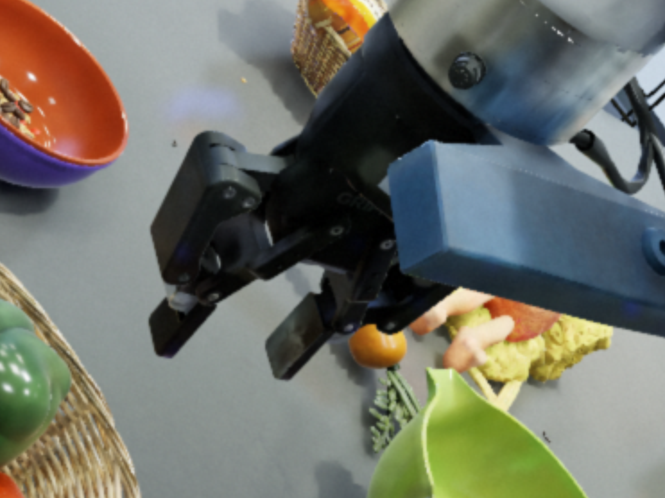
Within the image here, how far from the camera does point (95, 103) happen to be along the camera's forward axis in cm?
88.4

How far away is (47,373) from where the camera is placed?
0.606m

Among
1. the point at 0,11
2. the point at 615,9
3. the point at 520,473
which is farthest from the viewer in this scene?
the point at 520,473

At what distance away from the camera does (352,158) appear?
1.663 ft

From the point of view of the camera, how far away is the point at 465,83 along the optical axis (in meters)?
0.461

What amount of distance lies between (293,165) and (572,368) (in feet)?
2.690

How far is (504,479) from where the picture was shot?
923mm

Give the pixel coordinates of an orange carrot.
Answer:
(388,352)

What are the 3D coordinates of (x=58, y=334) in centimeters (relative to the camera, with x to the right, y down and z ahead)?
(-12.8, 4.0, 66.5)

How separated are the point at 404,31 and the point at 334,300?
154mm

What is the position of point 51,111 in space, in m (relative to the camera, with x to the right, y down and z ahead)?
(-0.175, -0.085, 0.884)

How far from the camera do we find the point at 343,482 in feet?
2.919

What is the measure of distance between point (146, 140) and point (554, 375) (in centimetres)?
45.1

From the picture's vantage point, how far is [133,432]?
0.767 metres

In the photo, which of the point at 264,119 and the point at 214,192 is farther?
the point at 264,119

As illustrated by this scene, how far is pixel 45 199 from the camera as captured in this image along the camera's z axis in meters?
0.843

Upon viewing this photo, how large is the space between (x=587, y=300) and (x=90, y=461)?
0.914ft

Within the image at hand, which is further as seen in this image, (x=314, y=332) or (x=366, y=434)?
(x=366, y=434)
